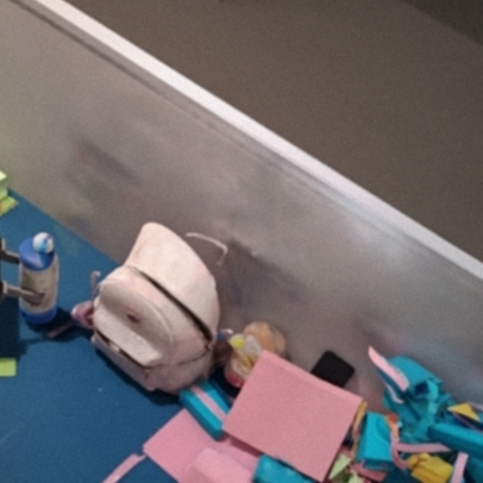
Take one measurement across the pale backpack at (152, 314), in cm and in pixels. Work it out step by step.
Actual size ≈ 30.3 cm
Opposite edges: (94, 272), (221, 365)
Size in the image = √((221 - 94)² + (365 - 272)²) = 157 px
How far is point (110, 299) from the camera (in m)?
1.47
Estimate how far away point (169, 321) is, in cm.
142.6
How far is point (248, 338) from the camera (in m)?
1.54
